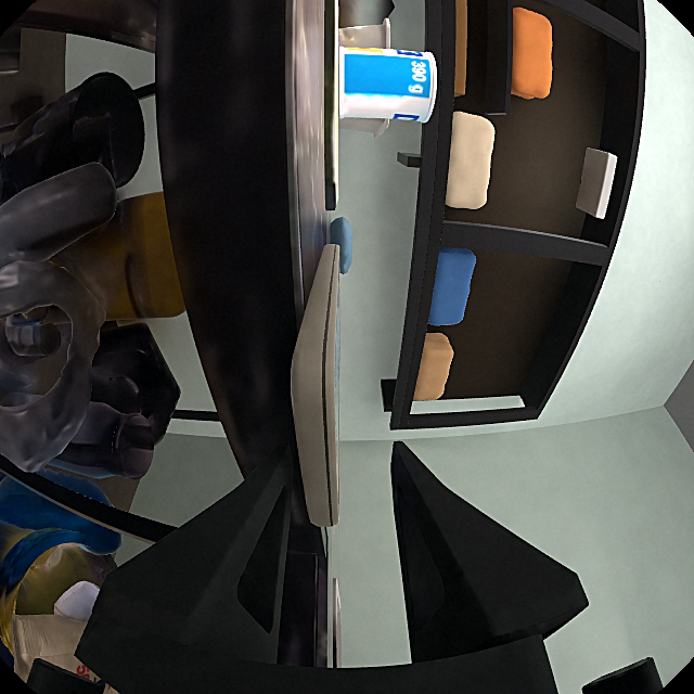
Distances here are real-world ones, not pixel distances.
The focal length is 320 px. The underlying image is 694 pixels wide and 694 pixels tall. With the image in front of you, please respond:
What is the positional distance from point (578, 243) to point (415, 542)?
0.74 metres

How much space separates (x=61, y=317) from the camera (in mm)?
442

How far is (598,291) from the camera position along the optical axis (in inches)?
24.81

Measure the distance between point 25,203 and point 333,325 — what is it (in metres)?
0.36

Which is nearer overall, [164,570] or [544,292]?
[164,570]

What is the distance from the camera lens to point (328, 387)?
0.07m

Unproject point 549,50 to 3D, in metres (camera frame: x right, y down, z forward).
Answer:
(0.381, -0.559, 0.329)

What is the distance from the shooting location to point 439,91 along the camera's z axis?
0.40 metres

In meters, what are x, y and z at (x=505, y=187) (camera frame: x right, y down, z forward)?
(0.358, -0.360, 0.599)

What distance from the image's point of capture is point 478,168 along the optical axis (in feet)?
1.64

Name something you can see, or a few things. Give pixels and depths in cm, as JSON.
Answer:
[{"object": "board", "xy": [332, 74], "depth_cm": 17.3}, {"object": "smartphone", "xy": [307, 393], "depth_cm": 7.5}]

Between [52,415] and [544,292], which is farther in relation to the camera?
[544,292]

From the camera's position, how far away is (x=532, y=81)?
1.236 feet

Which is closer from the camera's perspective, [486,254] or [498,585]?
[498,585]

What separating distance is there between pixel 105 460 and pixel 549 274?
1.03 metres

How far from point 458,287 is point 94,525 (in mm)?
787

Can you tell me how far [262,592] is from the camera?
0.07 m

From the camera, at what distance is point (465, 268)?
0.63 meters
